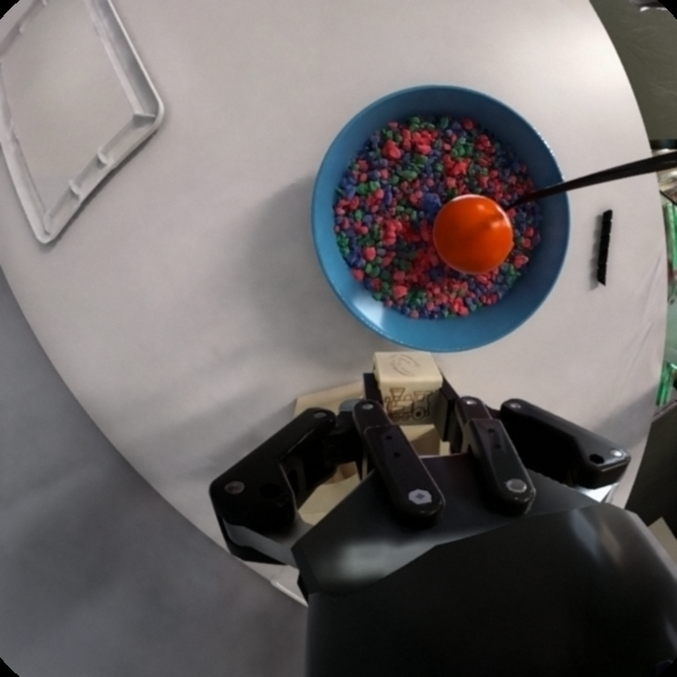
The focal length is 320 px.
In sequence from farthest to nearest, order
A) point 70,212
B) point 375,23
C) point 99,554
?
point 99,554 → point 70,212 → point 375,23

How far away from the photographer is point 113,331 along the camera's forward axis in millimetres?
287

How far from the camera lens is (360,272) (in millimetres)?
215

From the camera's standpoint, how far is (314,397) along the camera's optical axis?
0.302 meters

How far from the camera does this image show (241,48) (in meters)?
0.177

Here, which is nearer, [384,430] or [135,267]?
[384,430]

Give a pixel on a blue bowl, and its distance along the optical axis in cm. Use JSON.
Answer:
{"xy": [463, 335], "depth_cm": 21.9}

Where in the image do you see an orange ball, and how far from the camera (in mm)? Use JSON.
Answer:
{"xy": [479, 225], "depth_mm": 161}

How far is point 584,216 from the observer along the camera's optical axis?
0.225m

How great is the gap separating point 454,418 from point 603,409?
1.203 ft

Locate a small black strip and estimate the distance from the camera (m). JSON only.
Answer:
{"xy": [606, 226], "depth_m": 0.217}

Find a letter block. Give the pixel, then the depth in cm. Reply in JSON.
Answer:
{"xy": [404, 383], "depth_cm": 14.2}

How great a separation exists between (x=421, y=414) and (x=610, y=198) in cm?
29.3

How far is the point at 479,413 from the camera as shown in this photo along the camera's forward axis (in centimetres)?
11.0

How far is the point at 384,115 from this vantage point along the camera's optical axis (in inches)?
6.40

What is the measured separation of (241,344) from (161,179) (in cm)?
16.8

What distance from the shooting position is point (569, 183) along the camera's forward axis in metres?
0.124

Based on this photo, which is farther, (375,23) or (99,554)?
(99,554)

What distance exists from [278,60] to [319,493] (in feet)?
1.060

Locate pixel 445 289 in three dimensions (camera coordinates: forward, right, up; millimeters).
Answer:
(225, 79, 36)

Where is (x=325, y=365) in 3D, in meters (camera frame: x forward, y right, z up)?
(0.296, -0.012, -0.025)
